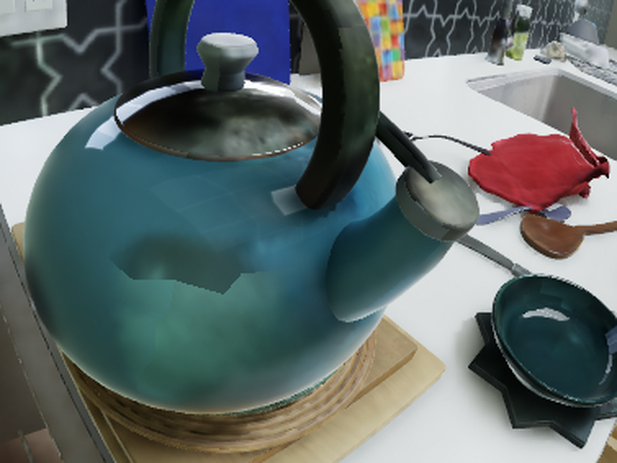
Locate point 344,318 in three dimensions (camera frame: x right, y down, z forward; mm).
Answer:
(15, 35, 187)

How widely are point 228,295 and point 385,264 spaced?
0.184 feet

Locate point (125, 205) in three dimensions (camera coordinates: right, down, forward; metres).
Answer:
(-0.068, -0.009, 0.163)

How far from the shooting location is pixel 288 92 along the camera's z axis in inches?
8.73

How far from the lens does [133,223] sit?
0.529 ft

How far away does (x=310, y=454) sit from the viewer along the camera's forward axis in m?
0.234

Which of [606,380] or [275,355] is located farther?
[606,380]

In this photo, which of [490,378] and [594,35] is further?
[594,35]

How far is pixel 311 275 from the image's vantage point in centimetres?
17.6

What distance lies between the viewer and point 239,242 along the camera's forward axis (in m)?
0.165

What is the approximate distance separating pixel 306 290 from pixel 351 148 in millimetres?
55

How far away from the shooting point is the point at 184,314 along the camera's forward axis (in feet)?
0.526

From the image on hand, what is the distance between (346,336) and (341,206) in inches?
2.18

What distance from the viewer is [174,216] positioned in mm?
163

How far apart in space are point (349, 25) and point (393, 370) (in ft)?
0.690

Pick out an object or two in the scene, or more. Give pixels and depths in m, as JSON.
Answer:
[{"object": "small wooden board", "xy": [154, 462], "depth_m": 0.202}, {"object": "teal kettle", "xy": [282, 252], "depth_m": 0.171}, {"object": "dark green dish", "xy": [545, 355], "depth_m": 0.315}, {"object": "red towel", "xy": [562, 169], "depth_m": 0.531}]

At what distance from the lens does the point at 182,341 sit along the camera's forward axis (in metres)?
0.162

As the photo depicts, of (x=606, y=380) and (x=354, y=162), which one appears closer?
(x=354, y=162)
